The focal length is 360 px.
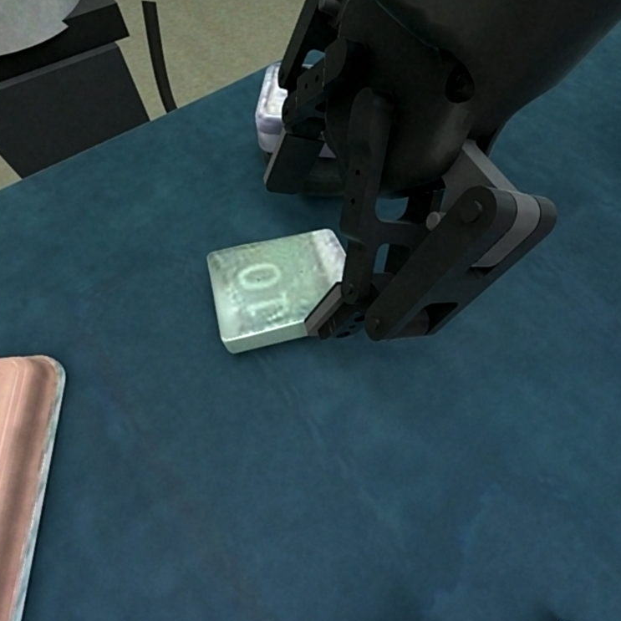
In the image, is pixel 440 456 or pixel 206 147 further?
pixel 206 147

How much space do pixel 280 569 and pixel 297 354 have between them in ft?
0.317

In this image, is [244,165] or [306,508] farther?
[244,165]

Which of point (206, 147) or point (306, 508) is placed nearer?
point (306, 508)

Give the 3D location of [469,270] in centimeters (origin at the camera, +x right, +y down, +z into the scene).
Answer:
(4.6, -1.2, 10.5)

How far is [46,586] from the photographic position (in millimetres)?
151

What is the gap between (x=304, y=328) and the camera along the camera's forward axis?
0.617 feet

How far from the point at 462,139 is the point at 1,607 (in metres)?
0.231

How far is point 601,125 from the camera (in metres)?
0.283

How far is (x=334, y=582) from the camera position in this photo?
0.153 m

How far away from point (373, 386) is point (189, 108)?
258 mm

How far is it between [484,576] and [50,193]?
0.330m

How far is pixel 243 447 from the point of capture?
0.176 m

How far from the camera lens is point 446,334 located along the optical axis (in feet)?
0.667

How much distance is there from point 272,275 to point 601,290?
196mm

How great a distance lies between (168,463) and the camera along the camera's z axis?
17.2 cm

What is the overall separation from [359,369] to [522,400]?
85 mm

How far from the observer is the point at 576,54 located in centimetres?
8.6

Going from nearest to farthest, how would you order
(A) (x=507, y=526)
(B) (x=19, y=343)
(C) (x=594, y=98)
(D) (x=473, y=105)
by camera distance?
(D) (x=473, y=105), (A) (x=507, y=526), (B) (x=19, y=343), (C) (x=594, y=98)

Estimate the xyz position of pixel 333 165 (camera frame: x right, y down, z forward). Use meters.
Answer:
(0.015, -0.094, 0.235)

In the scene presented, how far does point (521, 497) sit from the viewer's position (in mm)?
168

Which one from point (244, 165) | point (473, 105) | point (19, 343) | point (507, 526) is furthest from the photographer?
point (244, 165)

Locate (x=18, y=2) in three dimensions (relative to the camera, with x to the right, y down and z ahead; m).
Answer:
(-0.221, -0.234, 0.272)
